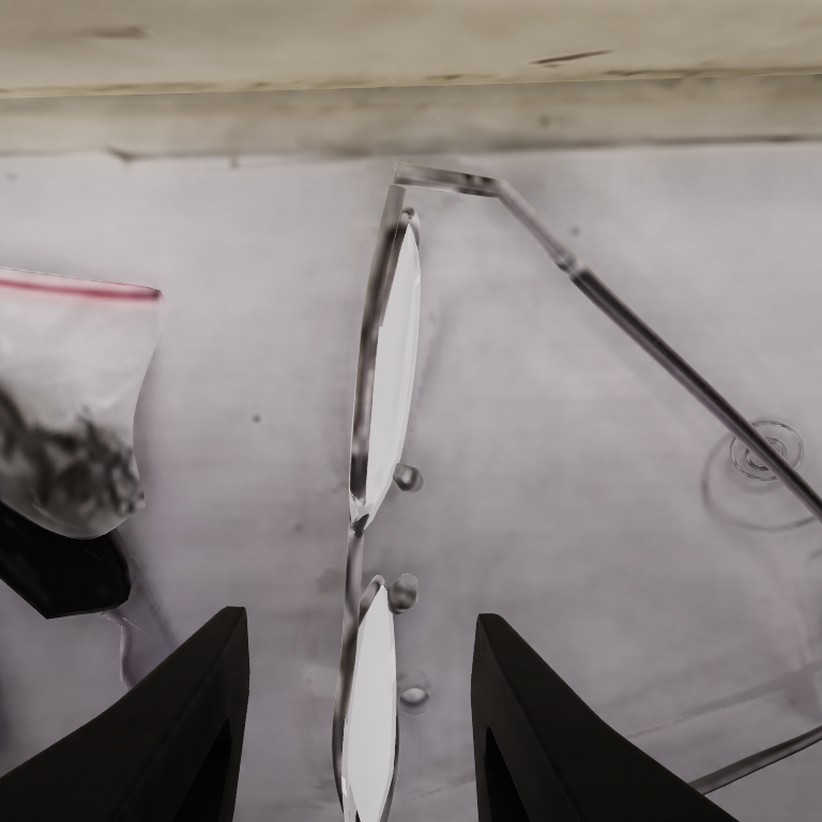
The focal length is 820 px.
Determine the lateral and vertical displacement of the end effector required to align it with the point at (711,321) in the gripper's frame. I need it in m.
0.066 meters right and 0.026 meters up
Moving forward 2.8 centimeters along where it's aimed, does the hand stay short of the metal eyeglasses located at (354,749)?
No
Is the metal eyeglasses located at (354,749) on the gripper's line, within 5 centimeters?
Yes
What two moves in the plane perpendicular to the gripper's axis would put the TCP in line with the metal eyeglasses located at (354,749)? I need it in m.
0.002 meters left and 0.035 meters down
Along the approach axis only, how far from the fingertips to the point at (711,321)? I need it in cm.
Around 6.1 centimeters
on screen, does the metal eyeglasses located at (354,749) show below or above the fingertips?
Below
